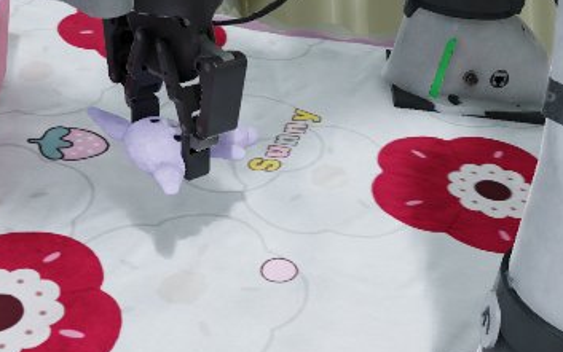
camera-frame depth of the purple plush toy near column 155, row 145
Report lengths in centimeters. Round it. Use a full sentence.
Seen from the camera, the purple plush toy near column 155, row 145 lies at a depth of 60 cm.
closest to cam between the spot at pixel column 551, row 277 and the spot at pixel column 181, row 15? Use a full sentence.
Comparing how far the spot at pixel column 551, row 277 and the spot at pixel column 181, row 15 are from the camera, the nearer is the spot at pixel column 551, row 277.
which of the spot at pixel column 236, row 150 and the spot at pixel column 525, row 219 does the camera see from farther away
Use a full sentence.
Between the spot at pixel column 525, row 219 and the spot at pixel column 236, row 150, the one that lies farther from the camera is the spot at pixel column 236, row 150.
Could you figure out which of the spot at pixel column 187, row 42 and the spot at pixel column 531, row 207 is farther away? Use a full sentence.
Between the spot at pixel column 187, row 42 and the spot at pixel column 531, row 207, the one lying at greater depth is the spot at pixel column 187, row 42.
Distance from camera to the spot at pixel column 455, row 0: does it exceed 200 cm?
No
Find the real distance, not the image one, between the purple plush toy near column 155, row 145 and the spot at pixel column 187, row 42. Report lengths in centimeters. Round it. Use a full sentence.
Between the purple plush toy near column 155, row 145 and the spot at pixel column 187, row 42, the distance is 9 cm.
